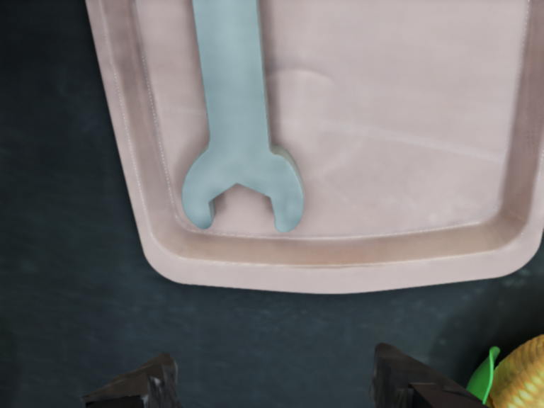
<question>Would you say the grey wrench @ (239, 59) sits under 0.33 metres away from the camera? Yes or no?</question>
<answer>yes</answer>
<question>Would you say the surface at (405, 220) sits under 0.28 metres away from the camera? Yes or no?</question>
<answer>yes</answer>
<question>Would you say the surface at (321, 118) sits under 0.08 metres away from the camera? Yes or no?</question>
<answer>no</answer>
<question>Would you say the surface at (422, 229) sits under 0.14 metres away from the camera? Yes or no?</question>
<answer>no</answer>
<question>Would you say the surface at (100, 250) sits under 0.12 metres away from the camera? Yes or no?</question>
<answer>no</answer>
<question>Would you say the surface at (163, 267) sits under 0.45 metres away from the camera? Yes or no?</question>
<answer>yes</answer>
